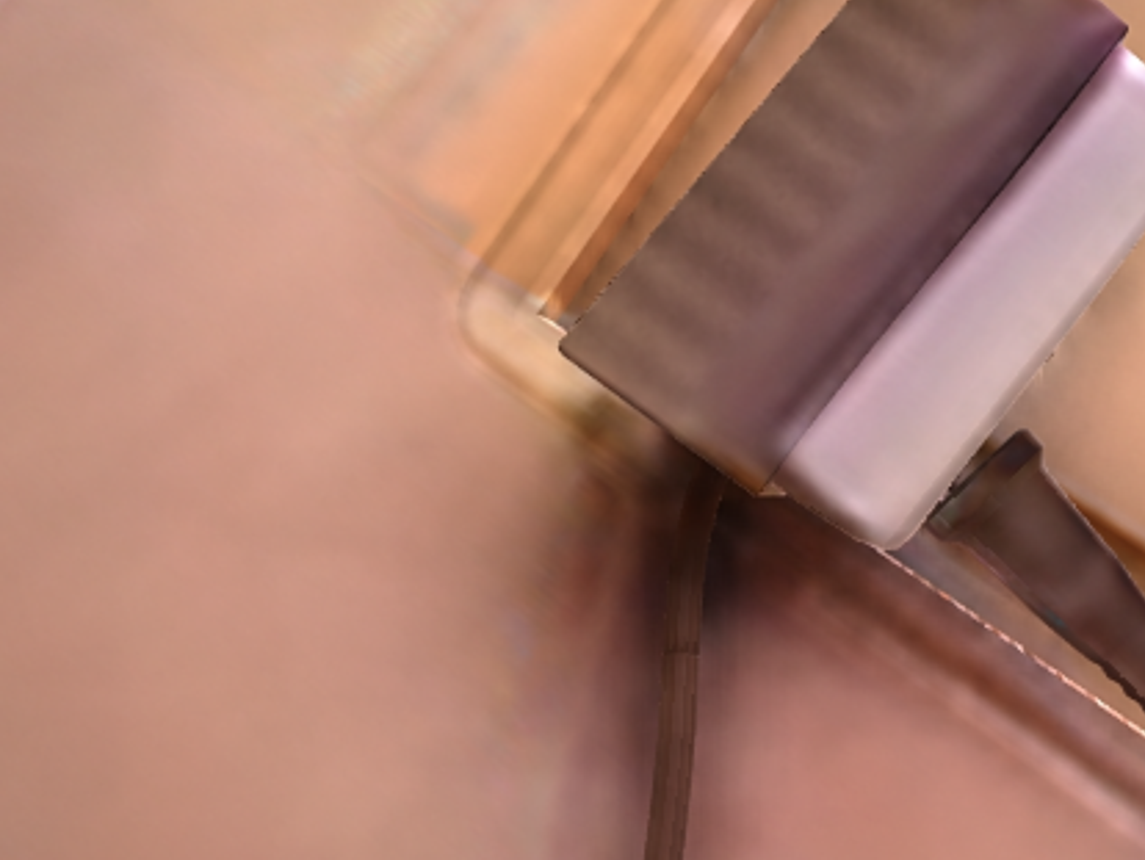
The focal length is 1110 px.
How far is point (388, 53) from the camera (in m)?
0.214
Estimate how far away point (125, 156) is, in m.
0.220
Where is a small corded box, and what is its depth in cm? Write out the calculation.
Location: (878, 335)
Edge pixels: (713, 464), (1103, 3)
Size in the image = sqrt((1103 - 713)**2 + (464 - 3)**2) = 604 px
True size ~ 8.2 cm
Depth = focal length * true size / size in the image = 1110 * 8.2 / 604 = 15.1 cm
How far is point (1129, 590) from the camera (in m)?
0.154
